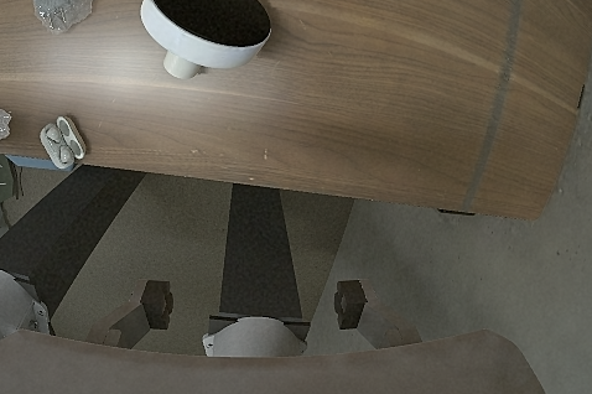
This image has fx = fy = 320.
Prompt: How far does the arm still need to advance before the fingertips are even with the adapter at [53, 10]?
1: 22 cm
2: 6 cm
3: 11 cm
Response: 1: 22 cm

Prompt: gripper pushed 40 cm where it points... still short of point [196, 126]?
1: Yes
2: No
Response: 2: No

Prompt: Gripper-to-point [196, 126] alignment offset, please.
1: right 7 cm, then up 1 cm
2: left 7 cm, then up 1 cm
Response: 2: left 7 cm, then up 1 cm

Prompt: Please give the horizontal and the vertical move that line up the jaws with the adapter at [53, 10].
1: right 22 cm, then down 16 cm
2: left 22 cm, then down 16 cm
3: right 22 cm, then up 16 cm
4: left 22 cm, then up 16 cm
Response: 4: left 22 cm, then up 16 cm

